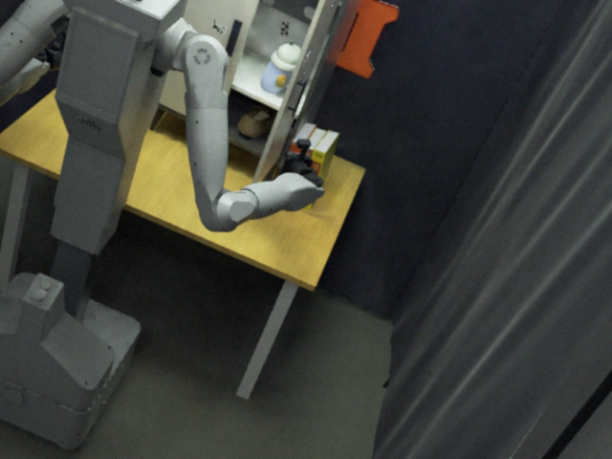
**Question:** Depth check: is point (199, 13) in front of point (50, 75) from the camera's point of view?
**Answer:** yes

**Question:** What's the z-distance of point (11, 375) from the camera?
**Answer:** The distance between the lens and point (11, 375) is 296 centimeters.

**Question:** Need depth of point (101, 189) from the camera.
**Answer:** The distance between the lens and point (101, 189) is 276 centimeters.

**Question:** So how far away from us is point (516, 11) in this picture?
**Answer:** The distance from the camera to point (516, 11) is 331 centimeters.

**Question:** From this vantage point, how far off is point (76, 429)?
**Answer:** Relative to the camera, point (76, 429) sits at a depth of 304 centimeters.

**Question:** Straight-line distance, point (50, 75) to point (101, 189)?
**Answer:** The distance of point (50, 75) from point (101, 189) is about 139 centimeters.

